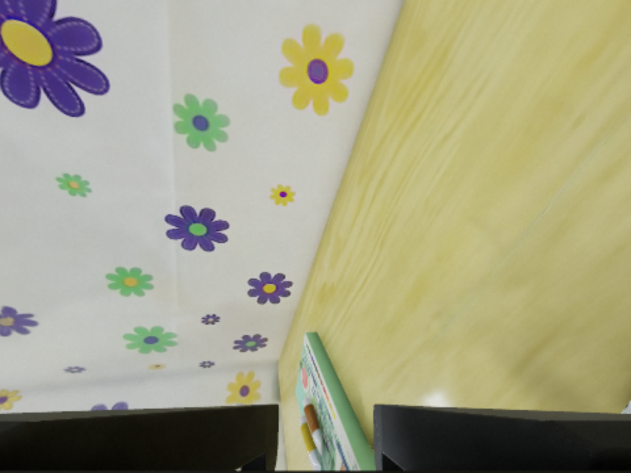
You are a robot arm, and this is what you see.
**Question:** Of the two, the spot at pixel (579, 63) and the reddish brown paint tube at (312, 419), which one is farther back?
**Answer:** reddish brown paint tube at (312, 419)

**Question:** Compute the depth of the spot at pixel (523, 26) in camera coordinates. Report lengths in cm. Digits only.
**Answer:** 12.8

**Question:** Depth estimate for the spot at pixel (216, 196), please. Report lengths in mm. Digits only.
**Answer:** 332

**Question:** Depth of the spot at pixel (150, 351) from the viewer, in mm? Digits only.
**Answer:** 483

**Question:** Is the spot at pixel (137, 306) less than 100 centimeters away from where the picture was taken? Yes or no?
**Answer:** yes

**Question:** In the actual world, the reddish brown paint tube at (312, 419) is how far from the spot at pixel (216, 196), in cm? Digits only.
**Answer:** 26.6

